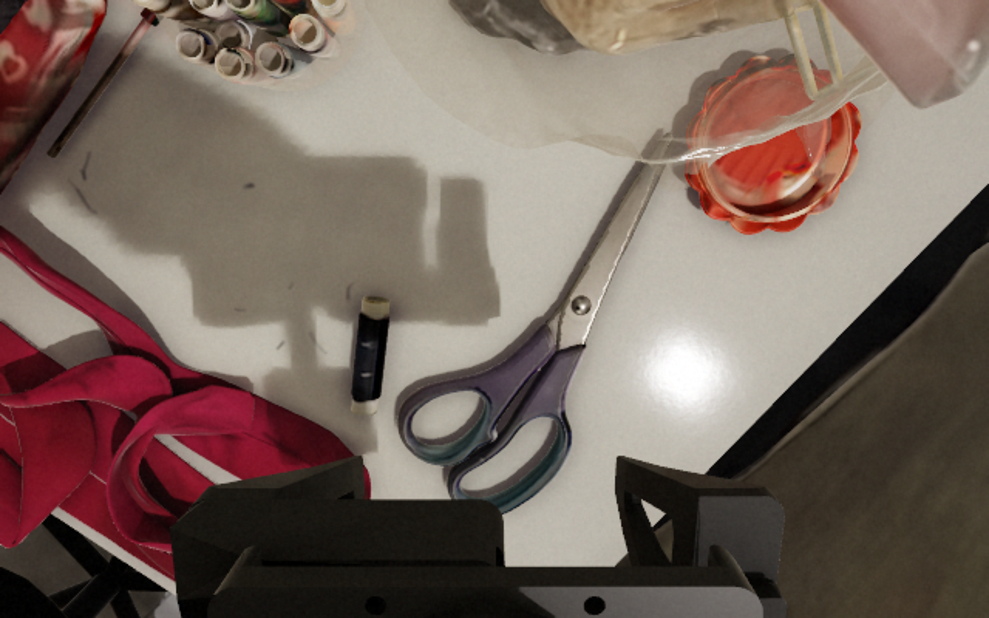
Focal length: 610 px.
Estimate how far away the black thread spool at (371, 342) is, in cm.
31.3
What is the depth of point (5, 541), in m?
0.318
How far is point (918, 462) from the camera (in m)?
0.644
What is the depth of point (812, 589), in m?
0.623
